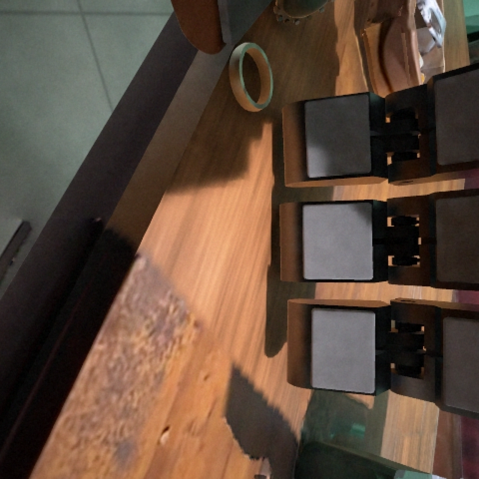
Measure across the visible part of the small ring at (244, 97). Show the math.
True size ≈ 2.1 cm
Edge pixels: (247, 43), (254, 111)
Size in pixels = √((254 − 247)² + (111 − 43)²) = 68 px
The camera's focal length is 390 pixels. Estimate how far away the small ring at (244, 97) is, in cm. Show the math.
Distance from the camera = focal length × true size / size in pixels = 390 × 2.1 / 68 = 12.0 cm
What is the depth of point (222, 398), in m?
0.128
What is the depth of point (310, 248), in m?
0.137
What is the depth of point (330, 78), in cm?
19.2
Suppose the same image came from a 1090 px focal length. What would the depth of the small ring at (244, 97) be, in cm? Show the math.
Distance from the camera = focal length × true size / size in pixels = 1090 × 2.1 / 68 = 33.7 cm
